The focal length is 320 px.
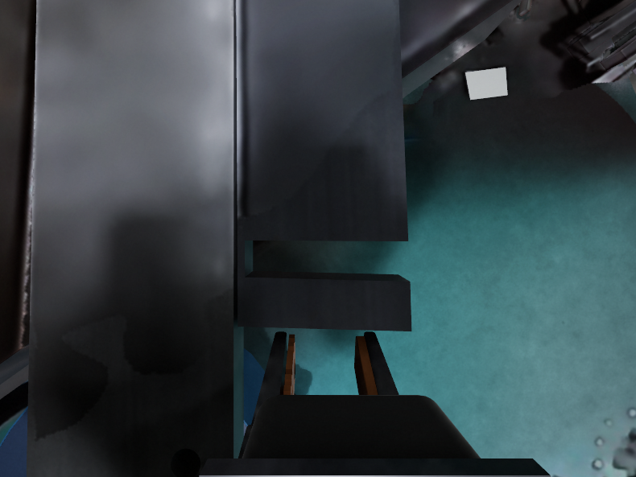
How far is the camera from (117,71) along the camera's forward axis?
10.1 cm

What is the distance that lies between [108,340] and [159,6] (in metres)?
0.112

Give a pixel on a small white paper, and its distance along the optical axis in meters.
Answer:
[497, 79], 0.856 meters

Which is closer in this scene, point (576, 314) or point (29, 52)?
point (29, 52)

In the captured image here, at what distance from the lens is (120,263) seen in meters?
0.105

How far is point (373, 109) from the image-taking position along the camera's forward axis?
0.341 ft

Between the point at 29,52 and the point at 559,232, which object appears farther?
the point at 559,232

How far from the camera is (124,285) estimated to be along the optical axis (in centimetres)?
10.5

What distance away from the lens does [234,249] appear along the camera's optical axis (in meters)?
0.107

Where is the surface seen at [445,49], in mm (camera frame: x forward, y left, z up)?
(121, -50, 75)

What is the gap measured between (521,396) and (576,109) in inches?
30.90

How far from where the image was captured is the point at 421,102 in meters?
0.857

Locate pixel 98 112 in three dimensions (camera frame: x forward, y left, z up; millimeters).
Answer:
(102, 73, 42)

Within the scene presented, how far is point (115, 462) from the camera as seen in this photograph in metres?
0.108

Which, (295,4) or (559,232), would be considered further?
(559,232)

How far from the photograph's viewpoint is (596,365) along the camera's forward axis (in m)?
0.904

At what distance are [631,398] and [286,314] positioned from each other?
4.003 ft

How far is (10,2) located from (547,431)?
4.010ft
